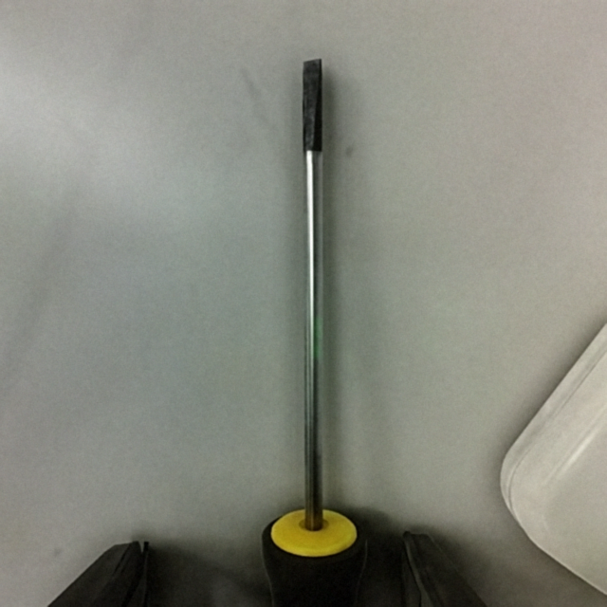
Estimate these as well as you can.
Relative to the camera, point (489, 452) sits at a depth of ten centimetres.
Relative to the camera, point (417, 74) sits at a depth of nine centimetres.
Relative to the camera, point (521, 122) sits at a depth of nine centimetres.
